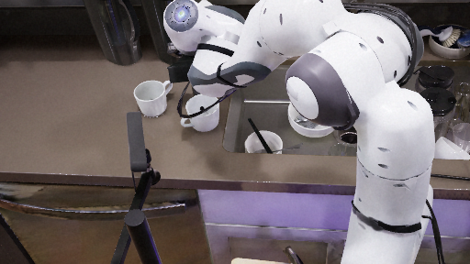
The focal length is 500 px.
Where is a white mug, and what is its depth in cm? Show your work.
Position in the image: (156, 101)
Edge pixels: (153, 80), (153, 118)
Span in pixels = 118 - 80 = 38 px
True span: about 10.8 cm
Distance from the camera = focal length * true span / span in pixels = 500 * 10.8 / 38 = 142.1 cm
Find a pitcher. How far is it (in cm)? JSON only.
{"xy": [121, 33], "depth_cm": 151.2}
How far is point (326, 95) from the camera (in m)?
0.660
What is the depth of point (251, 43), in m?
0.835
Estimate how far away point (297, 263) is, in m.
1.238
